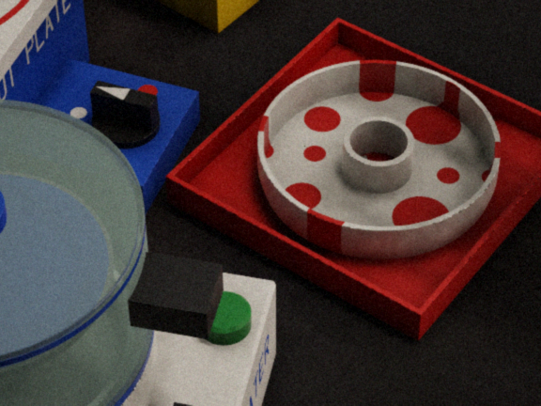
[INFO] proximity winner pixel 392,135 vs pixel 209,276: pixel 209,276
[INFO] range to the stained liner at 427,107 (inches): 34.4
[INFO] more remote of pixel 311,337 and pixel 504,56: pixel 504,56
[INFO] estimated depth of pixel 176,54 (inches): 36.1
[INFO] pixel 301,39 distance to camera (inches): 36.4
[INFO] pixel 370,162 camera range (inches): 32.1
